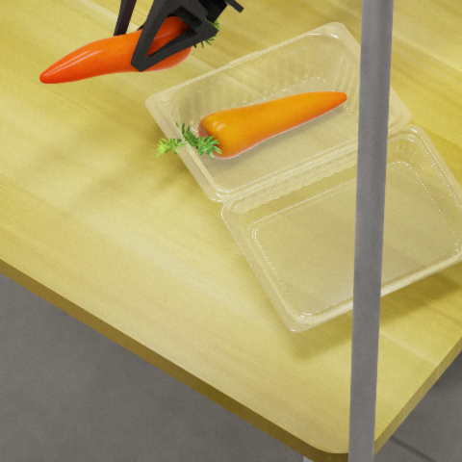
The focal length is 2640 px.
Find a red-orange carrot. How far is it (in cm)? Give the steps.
Position in the image: (74, 65)
Opposite edges: (89, 43), (94, 76)
Span in the image = √((94 − 89)² + (76 − 43)²) = 33 px
Physical span ≈ 3.0 cm
Distance from the camera = focal length × physical span / span in the image = 2640 × 3.0 / 33 = 240.0 cm
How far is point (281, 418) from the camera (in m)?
2.27
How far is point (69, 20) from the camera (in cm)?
255.2
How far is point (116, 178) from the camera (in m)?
2.43
